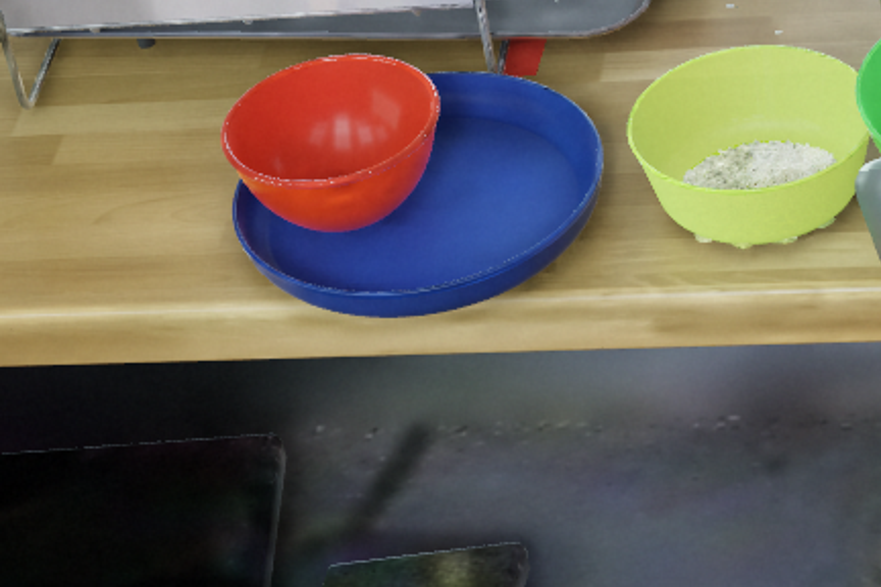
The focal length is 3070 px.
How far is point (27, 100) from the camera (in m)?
1.640
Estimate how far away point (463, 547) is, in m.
2.227
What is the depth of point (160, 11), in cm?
159.2
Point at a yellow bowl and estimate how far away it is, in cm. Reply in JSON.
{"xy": [706, 98], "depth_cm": 152.4}
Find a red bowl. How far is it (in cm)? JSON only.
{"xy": [313, 133], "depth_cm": 155.4}
